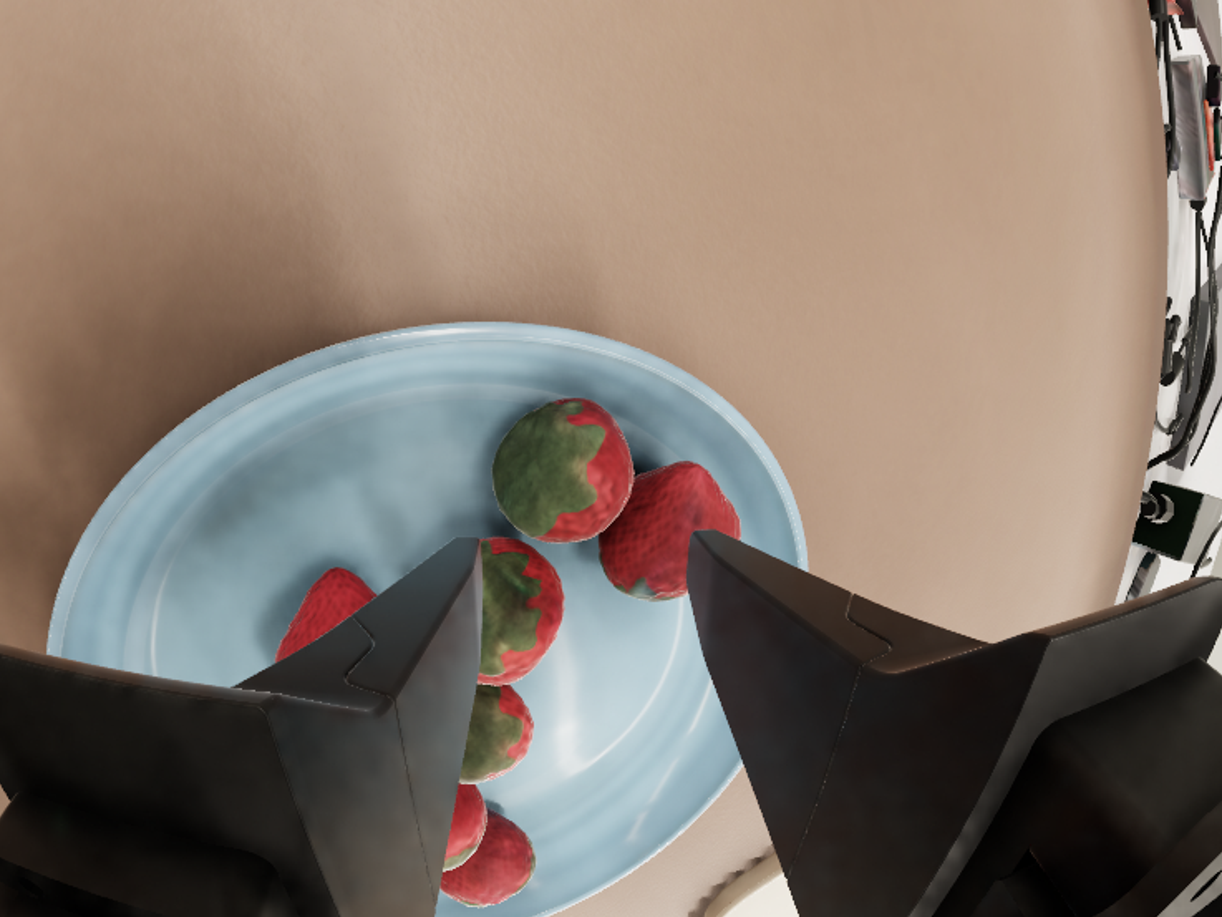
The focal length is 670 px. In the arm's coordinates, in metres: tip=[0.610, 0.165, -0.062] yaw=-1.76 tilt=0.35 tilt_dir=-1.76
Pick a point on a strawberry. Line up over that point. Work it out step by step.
Strawberry: pixel (576, 441)
Going straight down, the gripper lands at: (514, 488)
Gap right in the picture ≈ 0.012 m
Gap up in the picture ≈ 0.010 m
Picture right, in the arm's axes = (cos(yaw), sin(yaw)) = (cos(-1.76), sin(-1.76)) = (-0.188, -0.982)
Picture up, in the arm's axes = (-sin(yaw), cos(yaw)) = (0.982, -0.188)
Move = gap right × picture right + gap up × picture up = 0.012 × (-0.188, -0.982) + 0.010 × (0.982, -0.188) = (0.008, -0.014) m
Goal = tip + move = (0.610, 0.165) + (0.008, -0.014) = (0.618, 0.151) m
Distance to move = √(0.008² + (-0.014)²) = 0.016 m
Lined up already (within 0.02 m)? 0.016 < 0.02, so yes
